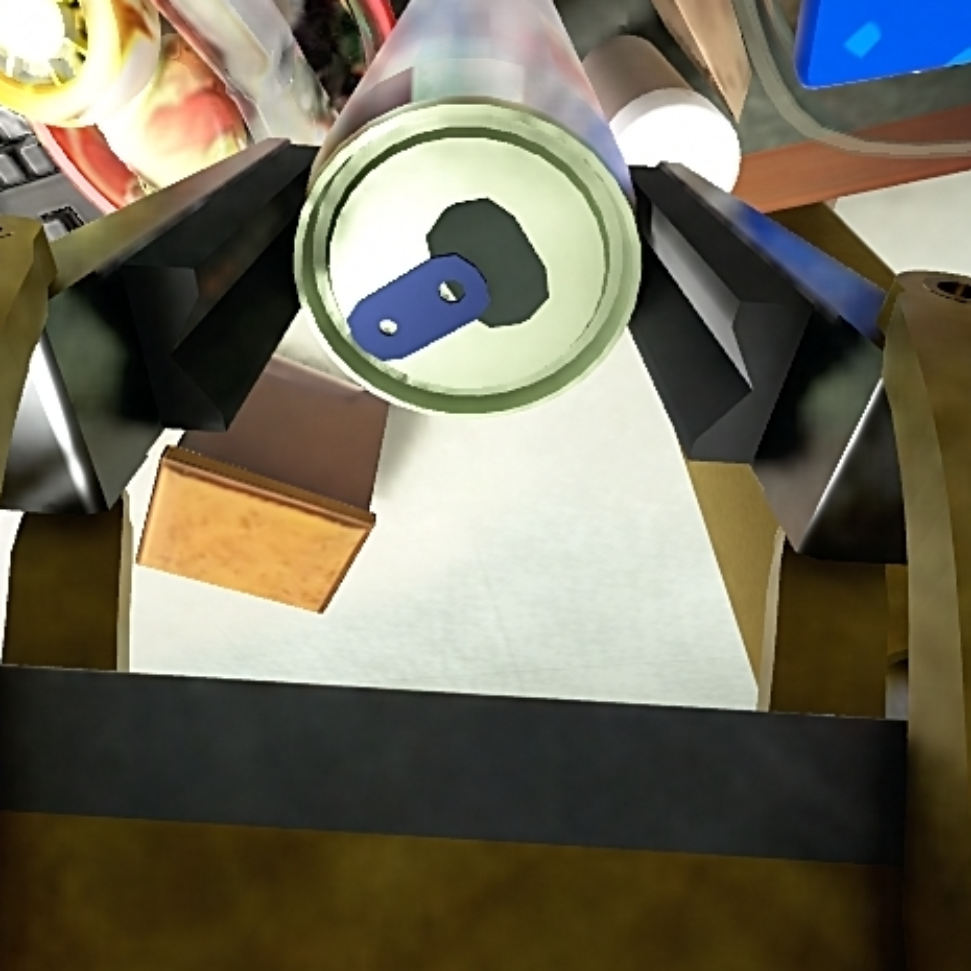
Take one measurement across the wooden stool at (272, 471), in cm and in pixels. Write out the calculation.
Real size ~ 40.8 cm
Edge pixels: (240, 592), (301, 363)
Size in pixels = sqrt((301 - 240)**2 + (592 - 363)**2) = 237 px
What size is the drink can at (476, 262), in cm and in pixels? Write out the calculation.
Real size ~ 6.8 cm
Edge pixels: (380, 51), (541, 404)
Size in pixels = sqrt((541 - 380)**2 + (404 - 51)**2) = 388 px
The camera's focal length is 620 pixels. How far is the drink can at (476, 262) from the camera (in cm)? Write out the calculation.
Depth = focal length * real size / size in pixels = 620 * 6.8 / 388 = 10.9 cm
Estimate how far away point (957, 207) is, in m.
0.886
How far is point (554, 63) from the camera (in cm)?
10.1
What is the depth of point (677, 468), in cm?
126.3
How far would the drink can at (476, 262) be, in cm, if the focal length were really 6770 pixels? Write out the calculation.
Depth = focal length * real size / size in pixels = 6770 * 6.8 / 388 = 118.6 cm
